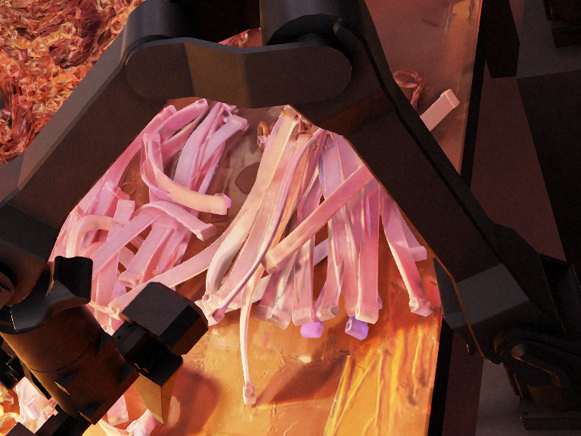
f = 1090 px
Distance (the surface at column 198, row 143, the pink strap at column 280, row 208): 9 inches
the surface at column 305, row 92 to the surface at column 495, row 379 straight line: 15 inches
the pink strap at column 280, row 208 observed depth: 39 inches
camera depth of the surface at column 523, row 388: 31 inches
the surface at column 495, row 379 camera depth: 34 inches
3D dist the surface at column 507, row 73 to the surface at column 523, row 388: 61 inches
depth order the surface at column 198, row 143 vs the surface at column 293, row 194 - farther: The surface at column 198, row 143
